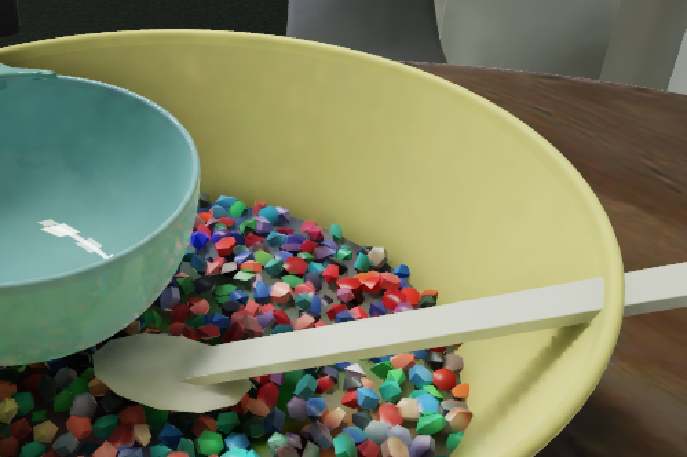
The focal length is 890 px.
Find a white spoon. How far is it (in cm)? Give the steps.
Location: (161, 368)
Opposite edges: (101, 381), (590, 321)
Apparent size = √((590 - 101)² + (381 - 321)²) = 493 px
Actual size ≈ 9.4 cm
Depth = focal length · actual size / apparent size = 890 · 9.4 / 493 = 17.0 cm
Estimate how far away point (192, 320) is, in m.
0.214
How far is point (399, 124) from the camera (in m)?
0.235
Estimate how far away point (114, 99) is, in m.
0.216
